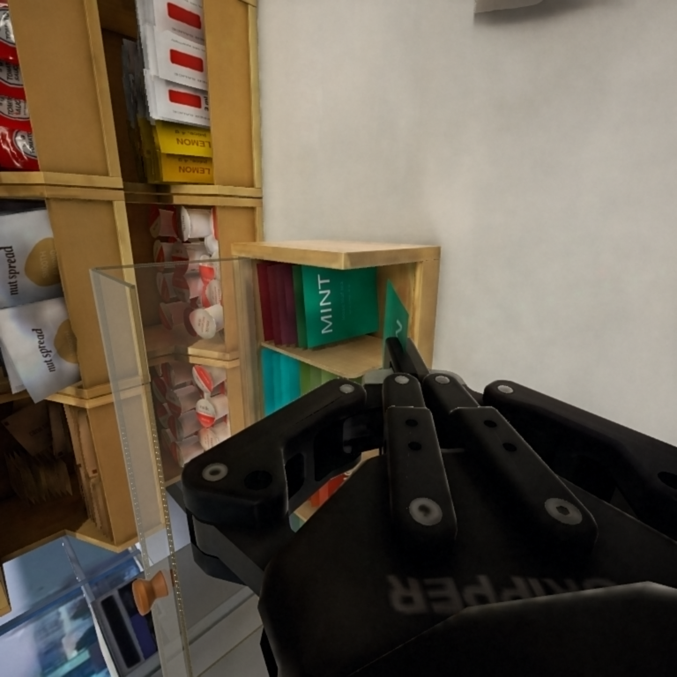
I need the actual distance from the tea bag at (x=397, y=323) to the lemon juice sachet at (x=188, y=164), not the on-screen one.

29.5 centimeters

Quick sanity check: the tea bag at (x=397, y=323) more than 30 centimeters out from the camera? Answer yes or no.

no

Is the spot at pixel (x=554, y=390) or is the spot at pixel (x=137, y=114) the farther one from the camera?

the spot at pixel (x=137, y=114)

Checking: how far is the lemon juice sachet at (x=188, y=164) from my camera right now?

35.2 centimeters

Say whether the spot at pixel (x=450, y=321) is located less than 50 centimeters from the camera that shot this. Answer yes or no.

yes

